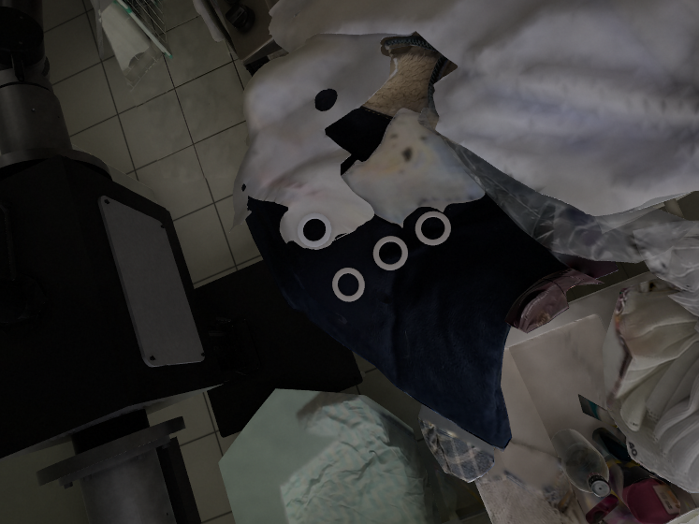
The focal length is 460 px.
From the camera's viewpoint, is the white ring at 328,225 closer in than the maroon pouch at 548,290? Return a boolean.
False
Guess how far the point at 685,521 is from the lens. [m] Leave out the unit.
0.796
So how far away from us is the point at 375,302 in this picture in m? Leave out the unit.
0.751
What's the distance to the point at 241,140 from the camera position in m? Leave out the unit.
2.019
what is distance between the point at 685,521 and the white ring at 328,225
[m] Leave out the unit.
0.803
Which is the more faraway one, the point at 72,275 or the point at 285,105?
point at 285,105
Taking depth into account, what's the distance between the point at 375,302 and the maroon pouch at 548,290 in m? Leave out the unit.
0.267
